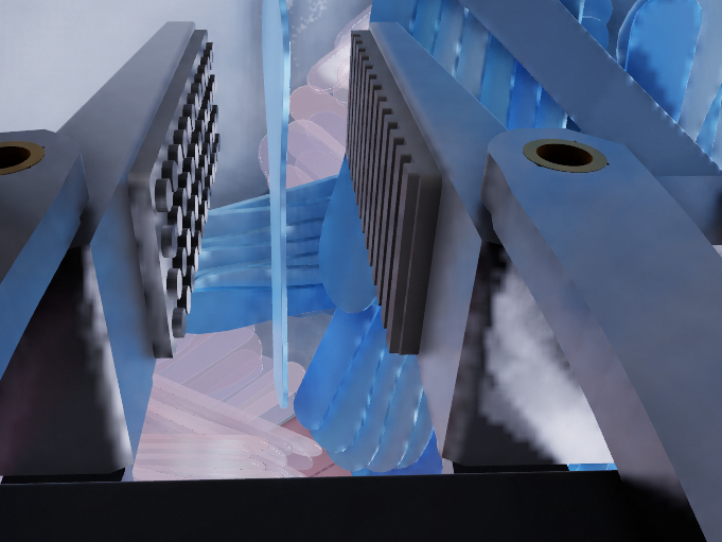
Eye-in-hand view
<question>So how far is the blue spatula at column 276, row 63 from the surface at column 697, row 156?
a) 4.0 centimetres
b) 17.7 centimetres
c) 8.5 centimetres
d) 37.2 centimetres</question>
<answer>c</answer>
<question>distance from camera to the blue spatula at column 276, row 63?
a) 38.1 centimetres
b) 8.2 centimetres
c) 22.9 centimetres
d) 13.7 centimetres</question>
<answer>d</answer>
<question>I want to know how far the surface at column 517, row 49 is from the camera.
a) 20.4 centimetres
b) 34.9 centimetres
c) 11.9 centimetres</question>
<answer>c</answer>
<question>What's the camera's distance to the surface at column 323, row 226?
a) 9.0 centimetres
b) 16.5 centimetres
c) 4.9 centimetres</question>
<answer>b</answer>
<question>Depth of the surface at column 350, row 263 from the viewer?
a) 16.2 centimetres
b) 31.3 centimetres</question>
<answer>a</answer>
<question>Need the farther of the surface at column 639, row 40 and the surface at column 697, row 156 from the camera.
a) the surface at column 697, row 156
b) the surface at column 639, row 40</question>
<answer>b</answer>
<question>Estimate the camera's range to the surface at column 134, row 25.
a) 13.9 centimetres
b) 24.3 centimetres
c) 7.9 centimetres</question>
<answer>a</answer>
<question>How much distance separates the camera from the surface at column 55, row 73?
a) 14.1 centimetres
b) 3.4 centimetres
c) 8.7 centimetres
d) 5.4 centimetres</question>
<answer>a</answer>
